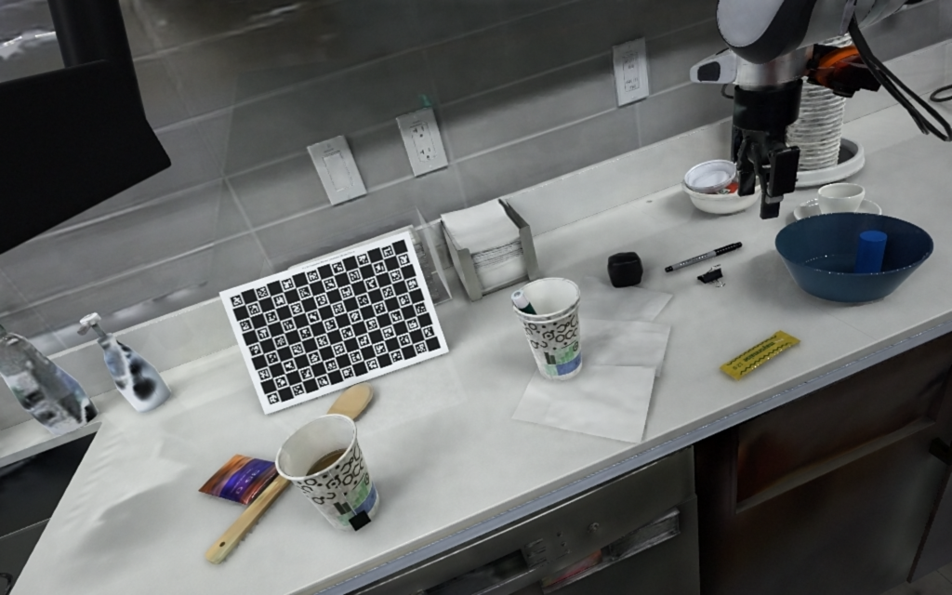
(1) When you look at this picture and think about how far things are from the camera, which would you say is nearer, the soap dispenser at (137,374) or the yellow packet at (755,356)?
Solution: the yellow packet
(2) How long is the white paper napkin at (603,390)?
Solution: 16.5 centimeters
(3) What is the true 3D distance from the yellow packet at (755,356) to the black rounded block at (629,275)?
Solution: 24.4 centimeters
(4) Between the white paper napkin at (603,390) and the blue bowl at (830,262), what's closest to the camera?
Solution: the white paper napkin
